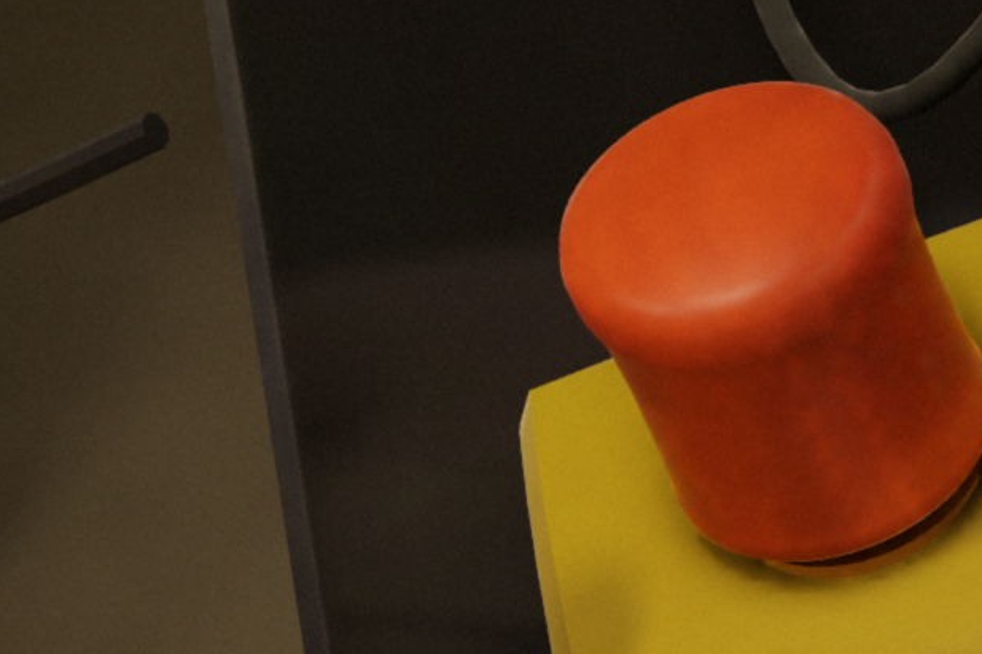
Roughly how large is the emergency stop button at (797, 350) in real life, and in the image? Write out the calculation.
Physical size ~ 5.1 cm
Opposite edges: (675, 105), (891, 537)
Apparent size = sqrt((891 - 675)**2 + (537 - 105)**2) = 483 px
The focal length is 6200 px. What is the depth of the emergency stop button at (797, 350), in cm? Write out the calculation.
Depth = focal length * physical size / apparent size = 6200 * 5.1 / 483 = 65.5 cm
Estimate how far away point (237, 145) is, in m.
0.849
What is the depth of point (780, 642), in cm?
65.4
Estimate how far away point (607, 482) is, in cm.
67.5
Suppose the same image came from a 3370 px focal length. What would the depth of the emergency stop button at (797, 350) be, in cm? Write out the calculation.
Depth = focal length * physical size / apparent size = 3370 * 5.1 / 483 = 35.6 cm
